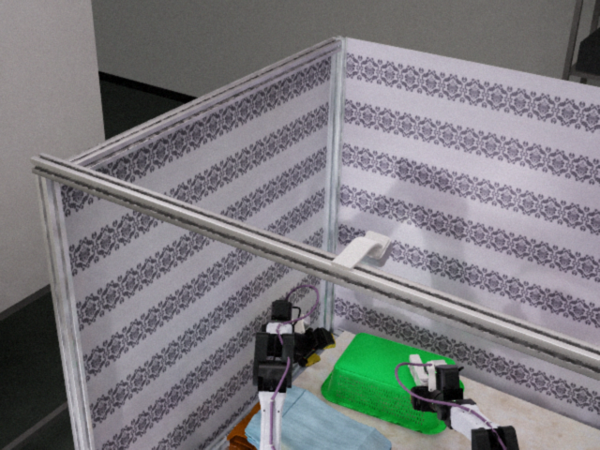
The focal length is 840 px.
Distance from the spot at pixel (522, 203) to the green basket at pixel (371, 363)?
Best guess: 0.62 metres.

is the green basket at pixel (371, 363) closer than 4.2 metres to the camera
Reply YES or NO.
YES

I want to know how far the spot at pixel (387, 374) is from the camera.
The depth is 2.35 metres.

Which is nearer in depth, the spot at pixel (408, 366) or the spot at pixel (92, 419)?
The closer one is the spot at pixel (92, 419).

Could you estimate how far the spot at pixel (366, 75) is from the camera?
Around 2.27 metres.

Calculate the distance from the spot at pixel (92, 419) to the spot at pixel (320, 142).
Looks like 0.99 metres.

depth of the spot at pixel (255, 157)
Its depth is about 2.10 metres.

Depth to the spot at pixel (522, 203), please.
Roughly 2.19 metres from the viewpoint.

